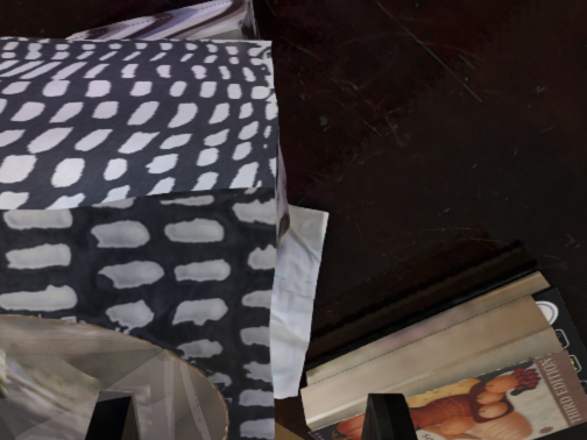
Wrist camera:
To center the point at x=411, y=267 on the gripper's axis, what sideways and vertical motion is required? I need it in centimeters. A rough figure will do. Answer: 13 centimeters to the right, then 16 centimeters down
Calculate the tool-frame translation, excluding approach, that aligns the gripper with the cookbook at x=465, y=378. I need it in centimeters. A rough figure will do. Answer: 17 centimeters to the right, then 22 centimeters down
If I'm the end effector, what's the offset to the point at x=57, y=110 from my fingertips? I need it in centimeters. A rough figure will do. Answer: 5 centimeters to the left, then 5 centimeters up, then 4 centimeters forward
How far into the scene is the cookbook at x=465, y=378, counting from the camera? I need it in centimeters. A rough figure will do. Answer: 39 centimeters
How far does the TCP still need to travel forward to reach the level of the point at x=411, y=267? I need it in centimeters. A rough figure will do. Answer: 25 centimeters
